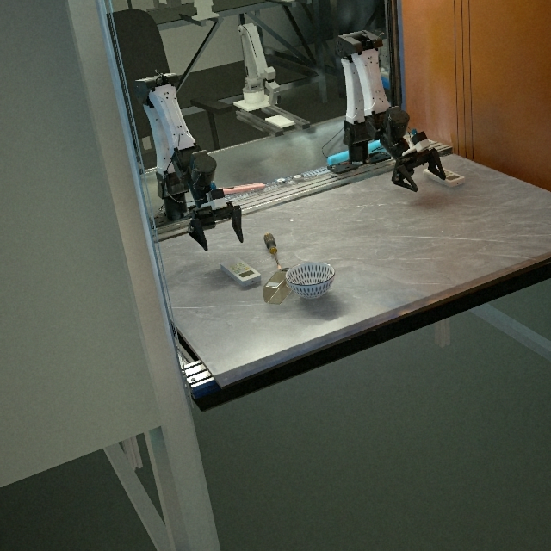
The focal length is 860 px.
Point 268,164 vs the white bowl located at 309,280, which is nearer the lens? white bowl located at 309,280
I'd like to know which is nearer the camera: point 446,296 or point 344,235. point 446,296
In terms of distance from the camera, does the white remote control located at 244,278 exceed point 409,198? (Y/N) N
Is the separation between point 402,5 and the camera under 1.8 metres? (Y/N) N
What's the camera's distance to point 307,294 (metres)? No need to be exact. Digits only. 1.9
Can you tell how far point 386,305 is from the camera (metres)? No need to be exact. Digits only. 1.9
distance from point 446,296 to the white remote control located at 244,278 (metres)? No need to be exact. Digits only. 0.5
